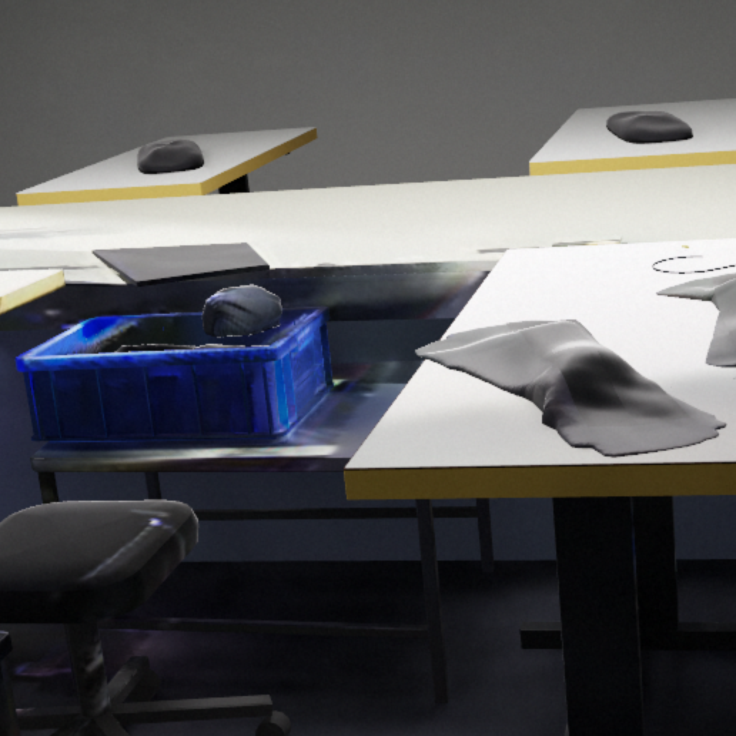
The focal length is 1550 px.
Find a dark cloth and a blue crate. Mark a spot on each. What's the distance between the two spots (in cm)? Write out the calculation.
Dark cloth: pixel (257, 303), depth ~ 300.5 cm
Blue crate: pixel (113, 392), depth ~ 283.9 cm
Offset across the image ~ 30.3 cm
Depth offset = 300.5 - 283.9 = 16.6 cm
Distance = sqrt(offset across the image**2 + depth offset**2) = sqrt(30.3**2 + 16.6**2) = 34.5 cm
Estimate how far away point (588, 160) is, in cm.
397.7
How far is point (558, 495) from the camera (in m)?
1.703
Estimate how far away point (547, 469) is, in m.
1.697
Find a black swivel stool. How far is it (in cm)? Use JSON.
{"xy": [49, 564], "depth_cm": 239.0}
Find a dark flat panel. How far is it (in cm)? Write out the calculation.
Pixel: (141, 274)
Opposite edges: (112, 268), (265, 260)
Apparent span = sqrt((265 - 112)**2 + (268 - 260)**2) = 153 px
Real span ~ 32.5 cm
Depth = focal length * real span / apparent span = 1550 * 32.5 / 153 = 329.2 cm
